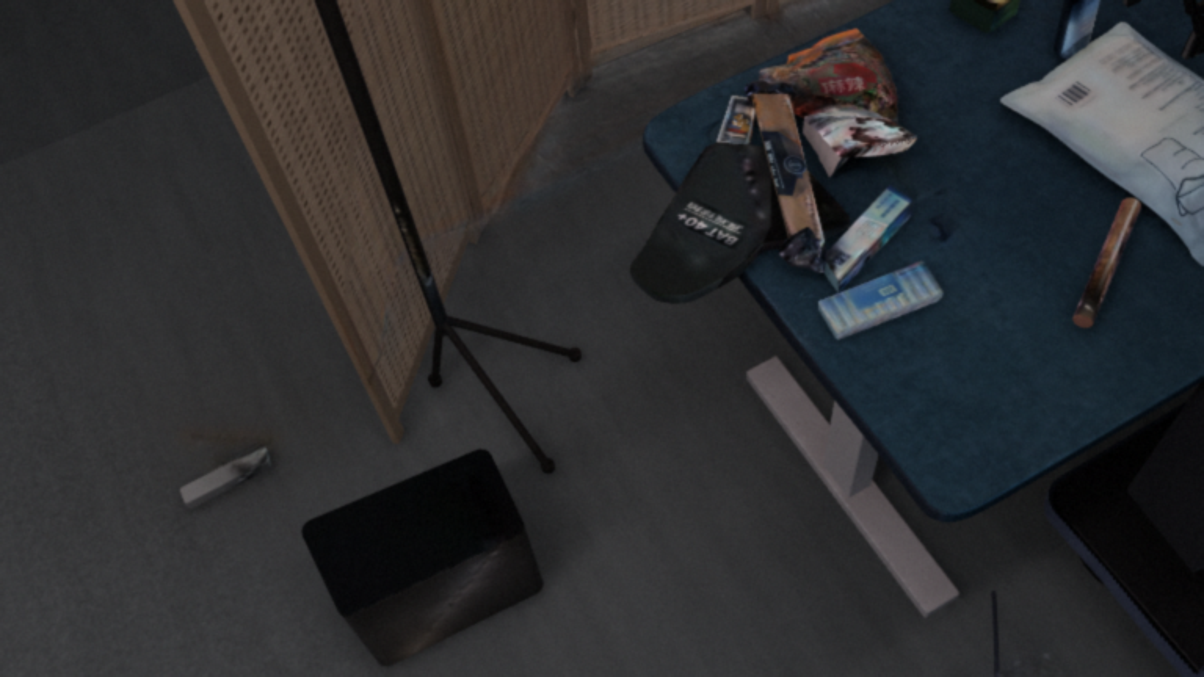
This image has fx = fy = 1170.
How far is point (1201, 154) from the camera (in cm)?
148.2
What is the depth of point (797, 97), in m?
1.60
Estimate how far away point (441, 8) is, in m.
2.07
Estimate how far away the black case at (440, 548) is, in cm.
181.2
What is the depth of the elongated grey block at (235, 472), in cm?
210.8
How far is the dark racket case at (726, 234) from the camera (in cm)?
157.5
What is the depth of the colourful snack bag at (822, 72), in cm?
160.8
